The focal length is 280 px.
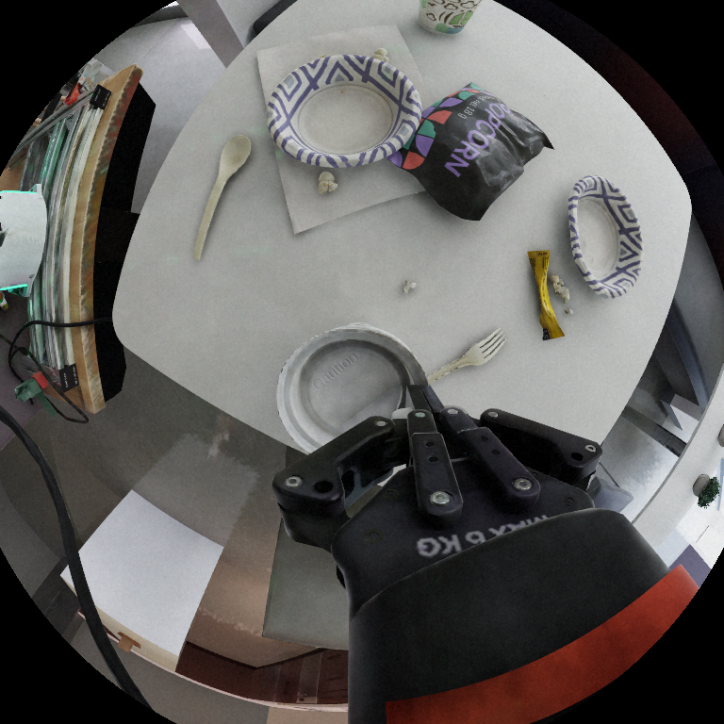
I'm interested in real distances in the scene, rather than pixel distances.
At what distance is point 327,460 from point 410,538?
0.134 ft

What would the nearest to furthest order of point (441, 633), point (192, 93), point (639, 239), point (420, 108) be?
point (441, 633) → point (420, 108) → point (639, 239) → point (192, 93)

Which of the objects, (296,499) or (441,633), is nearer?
(441,633)

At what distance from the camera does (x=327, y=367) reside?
17.5 cm

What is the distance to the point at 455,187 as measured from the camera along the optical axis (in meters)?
0.202

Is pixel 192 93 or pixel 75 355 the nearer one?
pixel 75 355

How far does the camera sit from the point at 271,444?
46.31 inches

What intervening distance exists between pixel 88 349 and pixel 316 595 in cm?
73.3

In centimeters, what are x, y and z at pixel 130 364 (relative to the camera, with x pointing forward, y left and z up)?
(107.3, 116.3, -1.2)

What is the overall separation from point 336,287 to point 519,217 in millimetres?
220

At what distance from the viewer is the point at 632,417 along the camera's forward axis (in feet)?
2.698

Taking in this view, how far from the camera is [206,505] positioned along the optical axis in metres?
1.317

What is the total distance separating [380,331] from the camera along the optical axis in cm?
17.0

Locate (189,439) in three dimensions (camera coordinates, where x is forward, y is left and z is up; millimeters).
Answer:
(1184, 867, -390)

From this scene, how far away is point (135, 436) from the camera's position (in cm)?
119.7

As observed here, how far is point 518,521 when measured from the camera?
61mm

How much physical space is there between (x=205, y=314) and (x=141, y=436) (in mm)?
1471

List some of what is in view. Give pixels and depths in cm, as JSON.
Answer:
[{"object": "black popcorn snack bag", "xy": [470, 146], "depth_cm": 18.2}, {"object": "long cord", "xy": [72, 325], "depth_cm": 25.5}, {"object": "cream utensil", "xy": [476, 357], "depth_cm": 28.0}, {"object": "cream spoon", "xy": [237, 148], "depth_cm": 22.2}, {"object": "yellow wrapper", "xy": [552, 325], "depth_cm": 27.0}, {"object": "white blue patterned bowl", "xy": [349, 130], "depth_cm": 22.1}]
